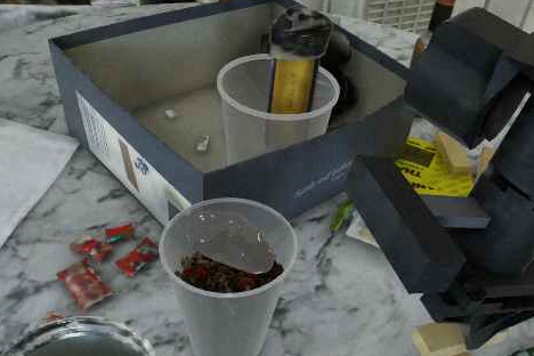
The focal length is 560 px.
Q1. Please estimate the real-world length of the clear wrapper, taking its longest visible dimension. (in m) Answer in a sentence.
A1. The longest measurement of the clear wrapper is around 0.068 meters.

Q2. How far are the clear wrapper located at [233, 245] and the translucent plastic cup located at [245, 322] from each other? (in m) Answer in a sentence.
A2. The clear wrapper located at [233, 245] and the translucent plastic cup located at [245, 322] are 0.058 meters apart.

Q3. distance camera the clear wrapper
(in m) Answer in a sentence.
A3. Seen from the camera, the clear wrapper lies at a depth of 0.421 meters.

